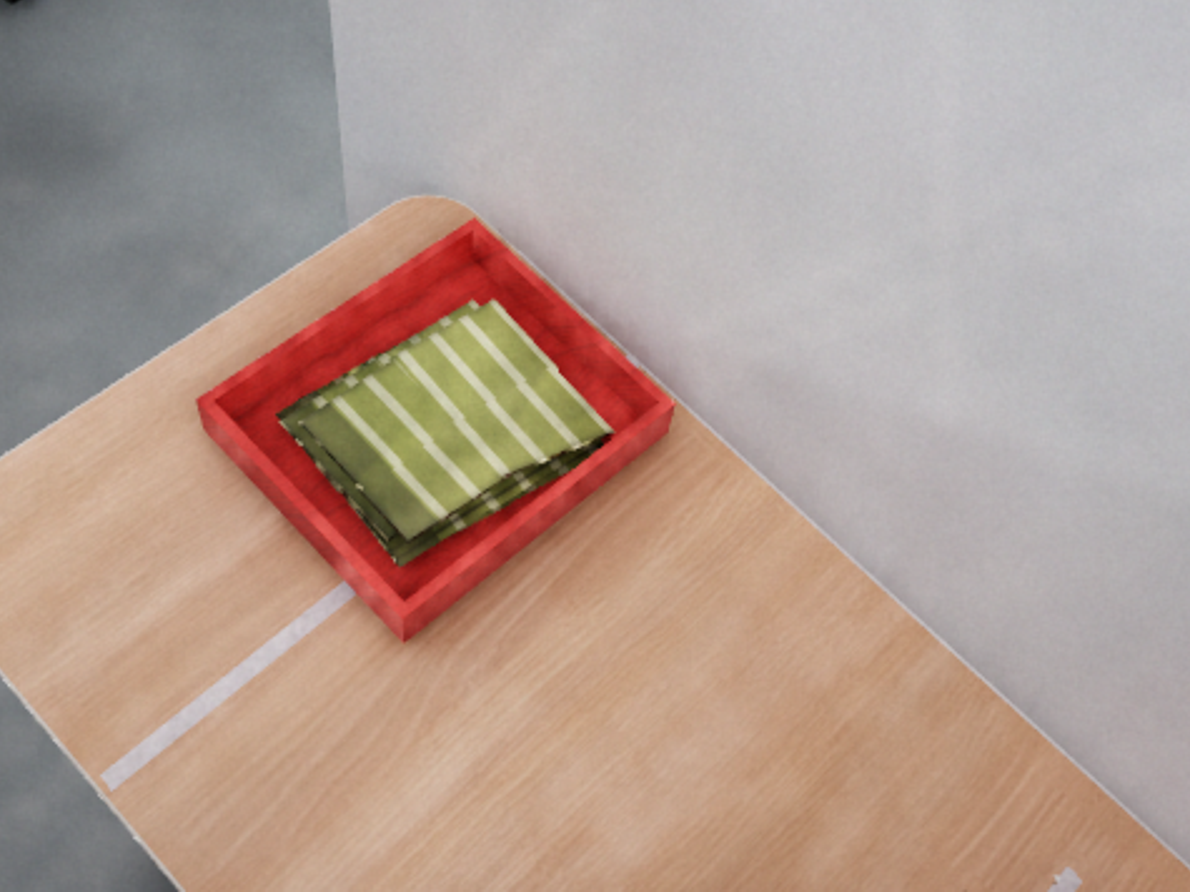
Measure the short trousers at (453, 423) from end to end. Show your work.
Physical span: about 17.3 cm
Edge pixels: (336, 490), (555, 366)
Apparent span = sqrt((555 - 336)^2 + (490 - 366)^2) = 252 px
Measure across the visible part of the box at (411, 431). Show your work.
Physical span: about 24.1 cm
Edge pixels: (294, 525), (569, 305)
Apparent span = sqrt((569 - 294)^2 + (525 - 305)^2) = 352 px
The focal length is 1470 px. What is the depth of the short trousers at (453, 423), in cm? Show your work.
Distance from the camera = focal length * physical span / apparent span = 1470 * 17.3 / 252 = 100.9 cm
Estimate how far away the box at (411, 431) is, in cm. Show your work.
Distance from the camera = focal length * physical span / apparent span = 1470 * 24.1 / 352 = 100.6 cm
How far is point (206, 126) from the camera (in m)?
2.05
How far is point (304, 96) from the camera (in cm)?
210.1
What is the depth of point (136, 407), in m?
0.98
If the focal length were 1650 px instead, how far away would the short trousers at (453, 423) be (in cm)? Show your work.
Distance from the camera = focal length * physical span / apparent span = 1650 * 17.3 / 252 = 113.3 cm
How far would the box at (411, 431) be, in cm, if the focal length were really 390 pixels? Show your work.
Distance from the camera = focal length * physical span / apparent span = 390 * 24.1 / 352 = 26.7 cm
